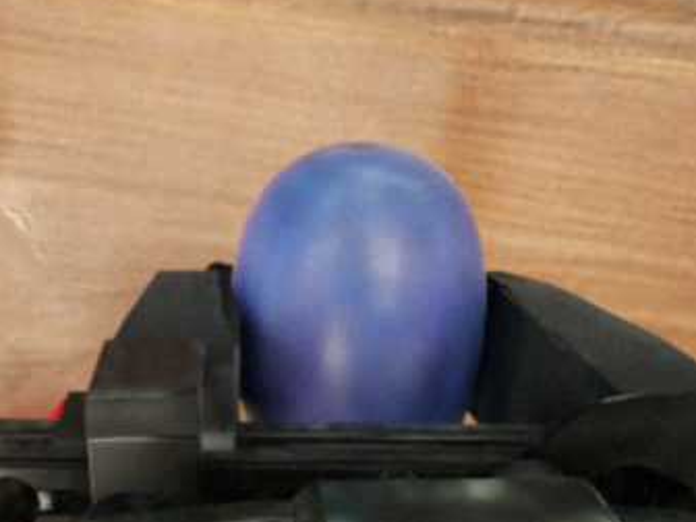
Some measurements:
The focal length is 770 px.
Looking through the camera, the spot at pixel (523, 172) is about 0.198 m away.
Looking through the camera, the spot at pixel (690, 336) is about 0.218 m away.
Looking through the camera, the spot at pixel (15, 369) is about 0.204 m away.
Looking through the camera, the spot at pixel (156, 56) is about 0.181 m away.
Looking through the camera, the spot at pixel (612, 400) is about 0.076 m away.
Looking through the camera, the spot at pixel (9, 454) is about 0.081 m away.
